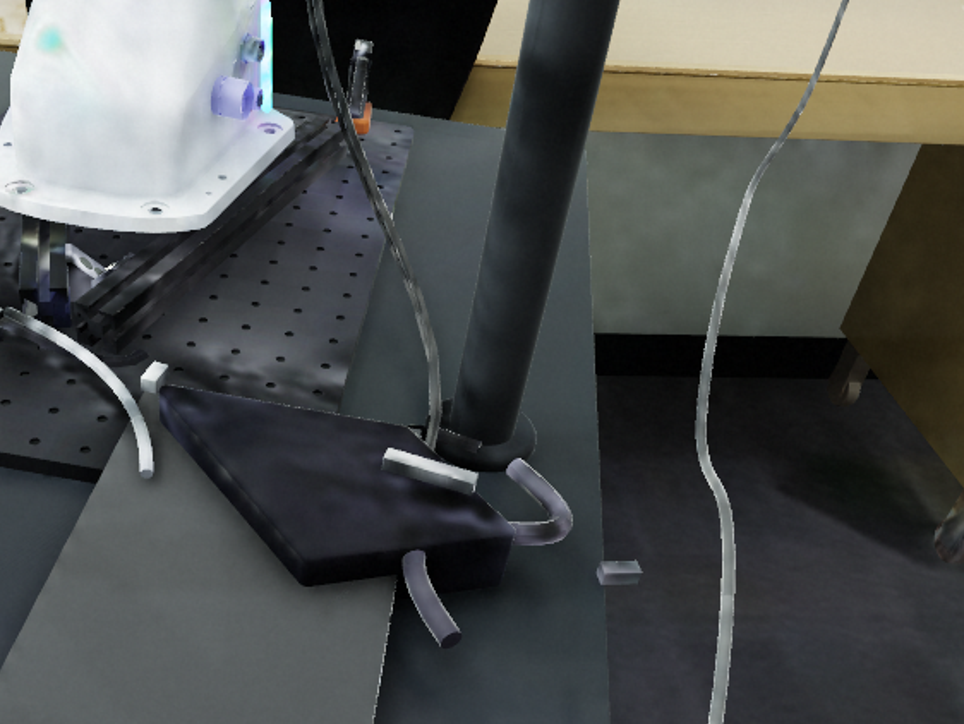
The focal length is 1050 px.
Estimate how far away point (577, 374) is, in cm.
61.2
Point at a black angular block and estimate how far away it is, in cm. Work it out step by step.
Position in the image: (268, 457)
Edges: (212, 481), (514, 533)
Apparent size = sqrt((514 - 212)**2 + (533 - 481)**2) = 306 px
True size ~ 13.9 cm
Distance = focal length * true size / apparent size = 1050 * 13.9 / 306 = 47.7 cm
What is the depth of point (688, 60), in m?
1.152
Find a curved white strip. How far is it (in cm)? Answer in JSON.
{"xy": [102, 368], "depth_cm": 54.0}
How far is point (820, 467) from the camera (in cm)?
193.7
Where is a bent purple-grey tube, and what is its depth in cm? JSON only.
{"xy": [542, 496], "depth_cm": 48.1}
